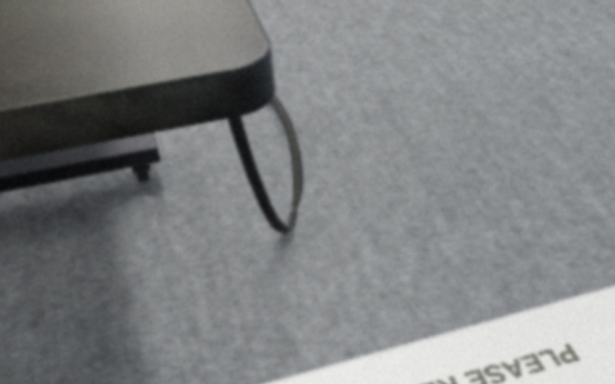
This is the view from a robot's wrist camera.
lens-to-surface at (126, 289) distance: 1.4 metres
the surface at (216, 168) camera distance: 1.6 metres
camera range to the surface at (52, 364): 1.3 metres
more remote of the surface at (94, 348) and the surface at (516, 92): The surface at (516, 92)
